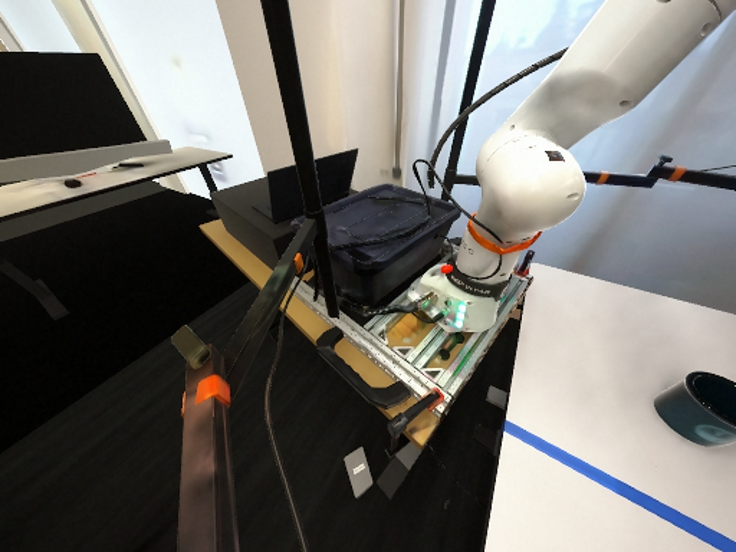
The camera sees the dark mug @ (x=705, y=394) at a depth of forty-six centimetres.
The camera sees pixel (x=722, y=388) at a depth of forty-four centimetres.
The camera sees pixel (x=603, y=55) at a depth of twenty-six centimetres.
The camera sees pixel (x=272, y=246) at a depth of sixty-seven centimetres.
